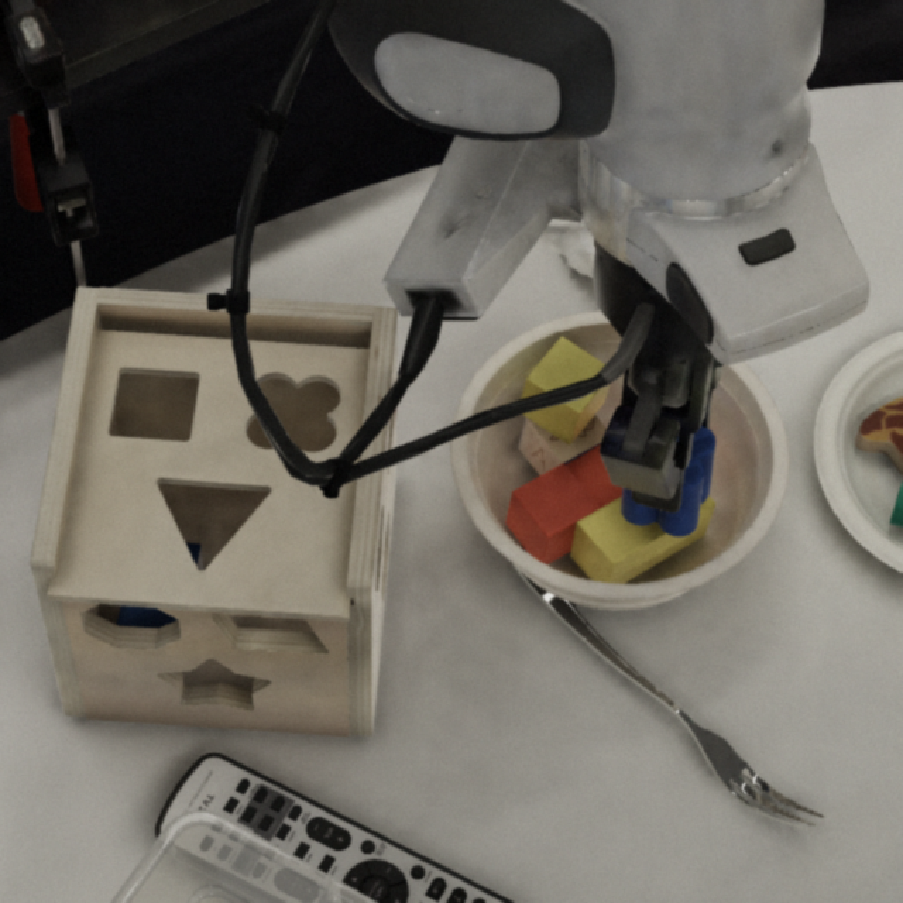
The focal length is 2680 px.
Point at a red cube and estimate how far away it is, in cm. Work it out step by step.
Position in the image: (550, 524)
Endpoints: (527, 484), (572, 541)
Apparent size = √((572 − 527)² + (541 − 484)²) = 73 px
Actual size ≈ 3.4 cm
Depth = focal length × actual size ÷ apparent size = 2680 × 3.4 ÷ 73 = 124.8 cm
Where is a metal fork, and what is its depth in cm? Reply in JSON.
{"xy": [707, 740], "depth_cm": 120.3}
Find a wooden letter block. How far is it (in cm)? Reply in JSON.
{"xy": [548, 446], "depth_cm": 124.7}
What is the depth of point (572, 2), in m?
0.933
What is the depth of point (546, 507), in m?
1.229
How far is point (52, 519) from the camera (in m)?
1.102
